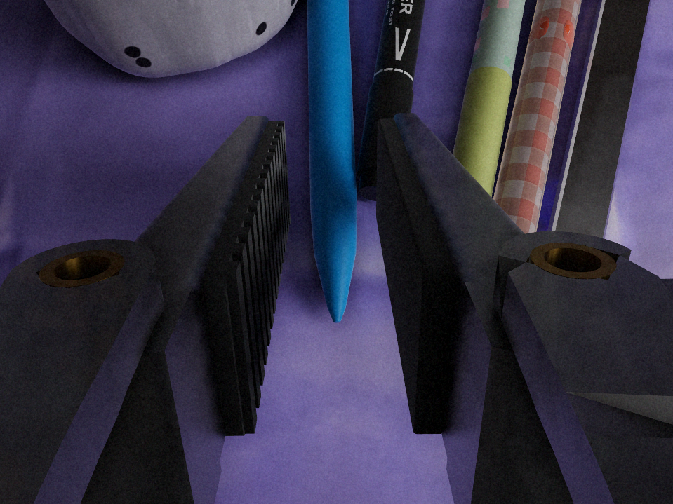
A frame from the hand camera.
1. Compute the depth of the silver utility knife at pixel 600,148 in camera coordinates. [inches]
Approximately 5.1 in.
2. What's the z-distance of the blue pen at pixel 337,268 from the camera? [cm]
The camera is 11.8 cm from the blue pen at pixel 337,268.
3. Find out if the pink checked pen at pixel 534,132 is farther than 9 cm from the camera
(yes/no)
yes
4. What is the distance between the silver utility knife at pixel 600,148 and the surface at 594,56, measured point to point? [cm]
I'd say 2.5 cm.
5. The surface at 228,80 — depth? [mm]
About 143 mm from the camera.
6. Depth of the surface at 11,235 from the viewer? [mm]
It's 130 mm away.
